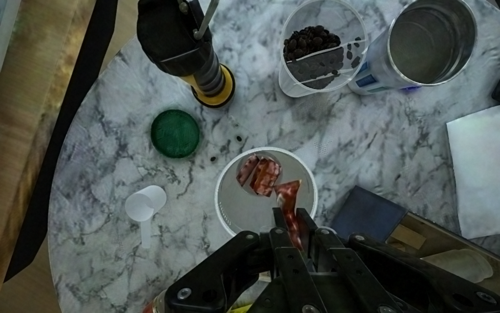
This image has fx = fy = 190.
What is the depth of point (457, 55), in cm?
22.3
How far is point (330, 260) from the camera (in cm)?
9.5
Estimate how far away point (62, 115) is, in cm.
33.2
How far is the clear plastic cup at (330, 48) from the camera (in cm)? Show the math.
Physical size: about 10.0 cm
Edges: (280, 48), (367, 48)
Size in pixels = 367 - 280 = 87 px
Depth = focal length * physical size / size in pixels = 190 * 10.0 / 87 = 21.8 cm
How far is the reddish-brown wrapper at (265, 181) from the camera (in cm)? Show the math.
Physical size: about 6.1 cm
Edges: (260, 194), (275, 162)
Size in pixels = sqrt((275 - 260)^2 + (194 - 162)^2) = 35 px
Depth = focal length * physical size / size in pixels = 190 * 6.1 / 35 = 33.1 cm
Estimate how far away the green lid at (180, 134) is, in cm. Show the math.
Physical size: about 8.9 cm
Edges: (150, 134), (201, 134)
Size in pixels = 201 - 150 = 51 px
Depth = focal length * physical size / size in pixels = 190 * 8.9 / 51 = 33.2 cm
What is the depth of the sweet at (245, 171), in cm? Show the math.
Physical size: about 5.6 cm
Edges: (238, 182), (256, 155)
Size in pixels = sqrt((256 - 238)^2 + (182 - 155)^2) = 32 px
Depth = focal length * physical size / size in pixels = 190 * 5.6 / 32 = 33.2 cm
